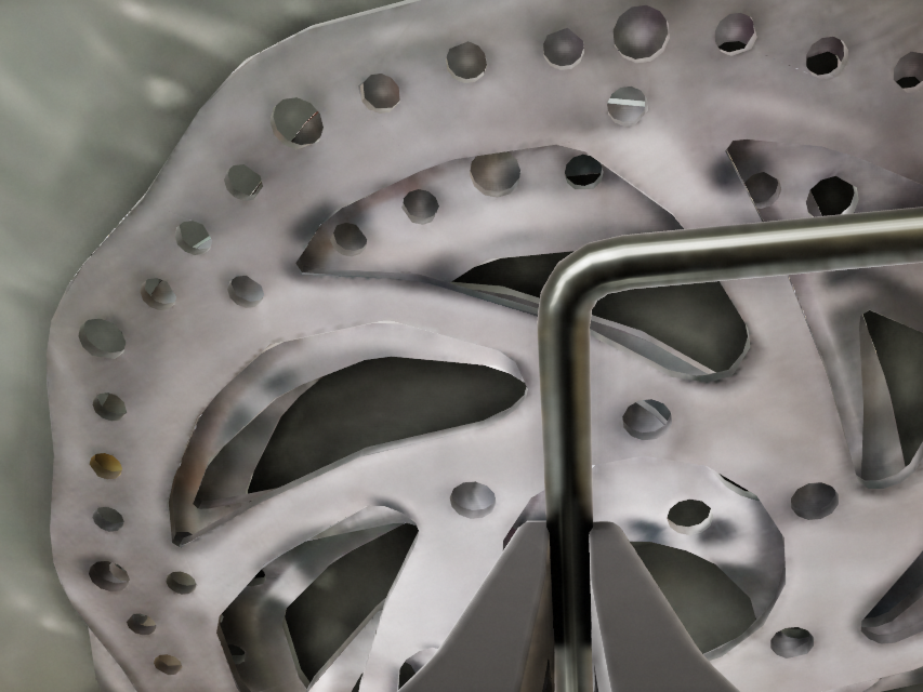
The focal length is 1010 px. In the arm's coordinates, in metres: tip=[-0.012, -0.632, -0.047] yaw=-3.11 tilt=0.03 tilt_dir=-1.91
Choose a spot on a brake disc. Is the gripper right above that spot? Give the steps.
Brake disc: at (867, 539)
Going straight down, the gripper lands at: (569, 490)
Gap right in the picture: about 0.037 m
Gap up in the picture: about -0.006 m
Picture right, in the arm's axes = (cos(yaw), sin(yaw)) = (cos(-3.11), sin(-3.11)) = (-1.000, -0.032)
Picture up, in the arm's axes = (-sin(yaw), cos(yaw)) = (0.032, -1.000)
Move = gap right * picture right + gap up * picture up = 0.037 * (-1.000, -0.032) + (-0.006) * (0.032, -1.000) = (-0.037, 0.005) m
Target = tip + move = (-0.012, -0.632) + (-0.037, 0.005) = (-0.049, -0.627) m
Length of the move = sqrt((-0.037)^2 + 0.005^2) = 0.037 m
Lined up (within 0.02 m)? 0.037 >= 0.02, so no
